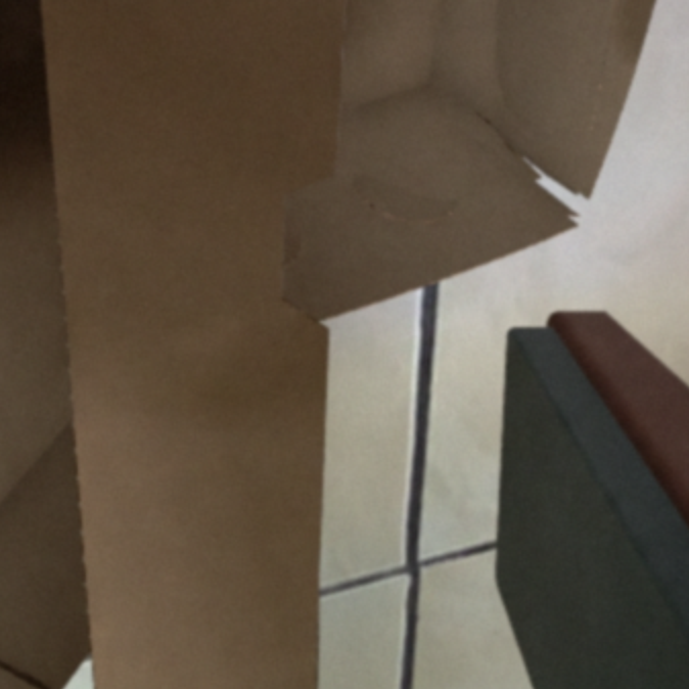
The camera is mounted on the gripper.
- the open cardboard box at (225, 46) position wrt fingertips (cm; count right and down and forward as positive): [0.2, -2.7, 2.0]
